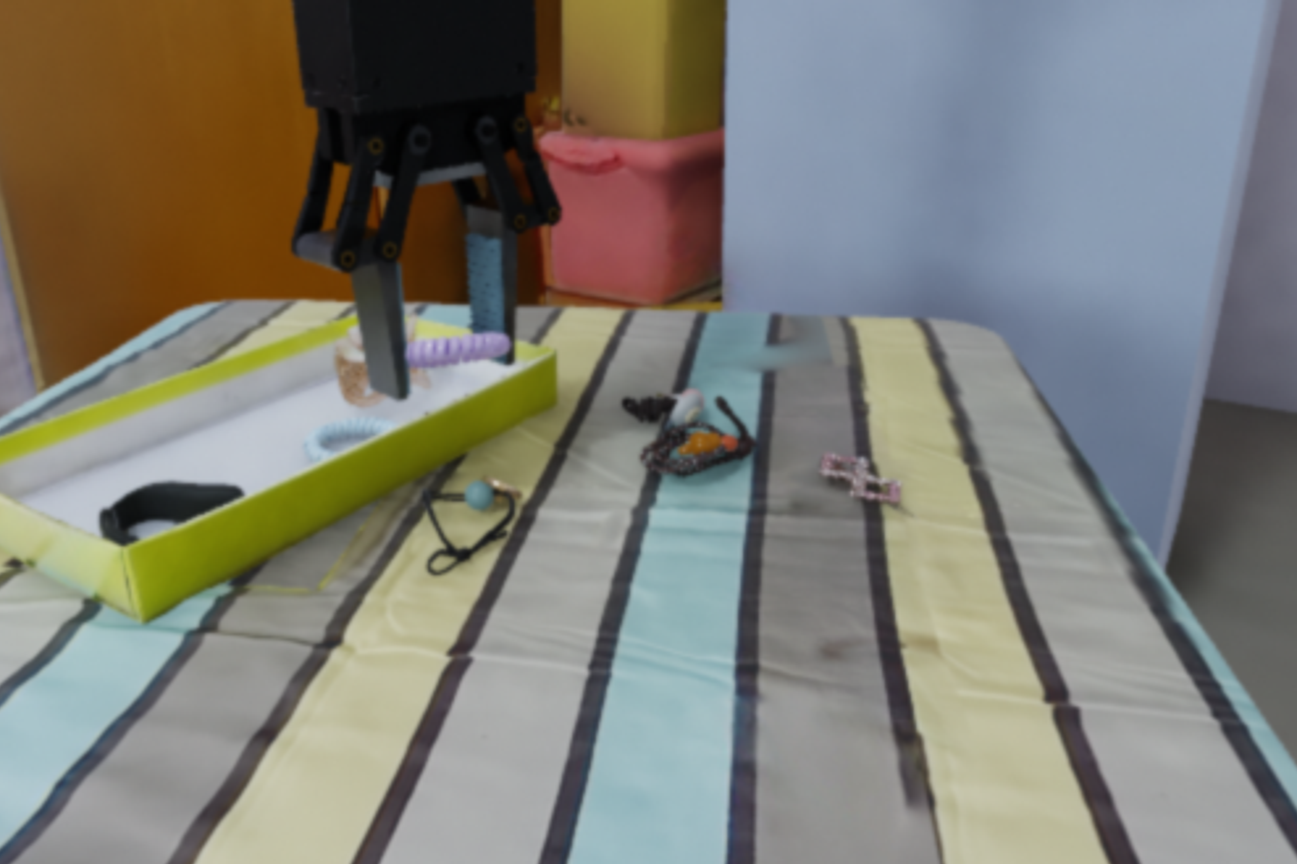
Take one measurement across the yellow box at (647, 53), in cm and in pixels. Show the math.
Actual size ≈ 20.1 cm
Edge pixels: (561, 53), (723, 53)
Size in pixels = 723 - 561 = 162 px
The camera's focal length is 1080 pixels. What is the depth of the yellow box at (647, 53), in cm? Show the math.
Distance from the camera = focal length × actual size / size in pixels = 1080 × 20.1 / 162 = 134.0 cm
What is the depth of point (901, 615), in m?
0.423
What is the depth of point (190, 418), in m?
0.606
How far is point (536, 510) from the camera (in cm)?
51.5
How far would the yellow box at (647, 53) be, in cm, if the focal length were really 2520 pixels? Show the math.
Distance from the camera = focal length × actual size / size in pixels = 2520 × 20.1 / 162 = 312.7 cm
